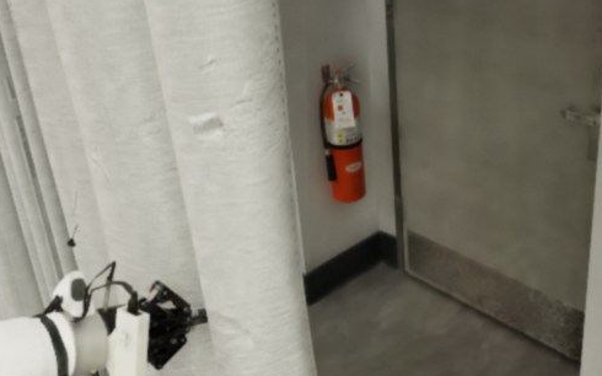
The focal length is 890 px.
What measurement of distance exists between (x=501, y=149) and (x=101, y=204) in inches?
73.69

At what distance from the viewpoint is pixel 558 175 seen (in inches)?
109.72

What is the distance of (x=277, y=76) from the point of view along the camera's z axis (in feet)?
3.59

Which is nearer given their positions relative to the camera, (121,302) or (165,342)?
(165,342)

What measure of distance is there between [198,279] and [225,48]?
16.85 inches

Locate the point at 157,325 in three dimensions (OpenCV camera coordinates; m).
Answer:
(-0.193, 0.184, 1.187)

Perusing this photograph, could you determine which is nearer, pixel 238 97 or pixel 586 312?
pixel 238 97

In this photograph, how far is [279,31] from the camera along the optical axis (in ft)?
3.60

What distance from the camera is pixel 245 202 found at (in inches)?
43.81

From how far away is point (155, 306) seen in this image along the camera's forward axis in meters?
1.19

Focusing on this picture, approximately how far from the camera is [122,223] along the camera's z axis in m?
1.29

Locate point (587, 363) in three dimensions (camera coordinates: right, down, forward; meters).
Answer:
(0.790, 0.483, 2.465)

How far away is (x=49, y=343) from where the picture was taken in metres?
1.07

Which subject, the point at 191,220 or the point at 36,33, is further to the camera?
the point at 36,33

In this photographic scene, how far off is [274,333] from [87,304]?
0.26m

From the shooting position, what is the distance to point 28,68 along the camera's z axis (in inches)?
53.98

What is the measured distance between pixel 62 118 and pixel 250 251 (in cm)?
44.7

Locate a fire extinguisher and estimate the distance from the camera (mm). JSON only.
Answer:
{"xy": [344, 157], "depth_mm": 3183}
